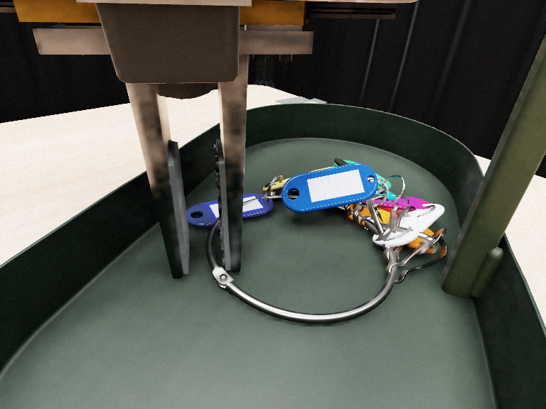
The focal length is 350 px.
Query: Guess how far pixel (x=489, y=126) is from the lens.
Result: about 1229 mm
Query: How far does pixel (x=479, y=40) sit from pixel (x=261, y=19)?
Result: about 1344 mm
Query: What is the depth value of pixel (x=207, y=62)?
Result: about 66 mm
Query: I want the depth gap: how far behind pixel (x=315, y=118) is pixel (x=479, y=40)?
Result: about 867 mm
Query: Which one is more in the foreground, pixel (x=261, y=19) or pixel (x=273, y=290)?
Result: pixel (x=261, y=19)
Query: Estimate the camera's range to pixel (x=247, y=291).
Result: about 139 mm
